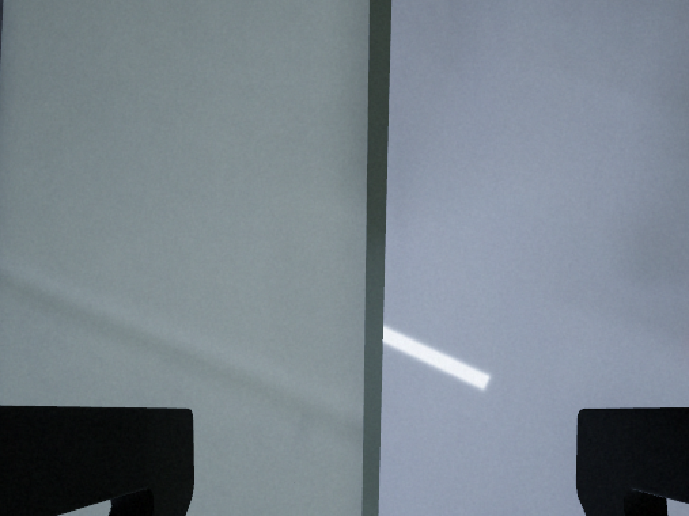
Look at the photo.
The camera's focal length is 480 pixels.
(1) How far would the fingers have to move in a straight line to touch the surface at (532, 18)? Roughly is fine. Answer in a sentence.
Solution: That's about 9 centimetres.
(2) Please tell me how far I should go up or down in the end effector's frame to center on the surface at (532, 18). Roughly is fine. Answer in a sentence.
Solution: Go 8 centimetres up.
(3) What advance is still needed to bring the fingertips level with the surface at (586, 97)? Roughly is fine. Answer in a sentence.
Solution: That'd be 3 centimetres.
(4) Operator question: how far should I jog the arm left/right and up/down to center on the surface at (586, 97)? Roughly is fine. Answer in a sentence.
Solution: Correction is 4 centimetres right and 6 centimetres up.
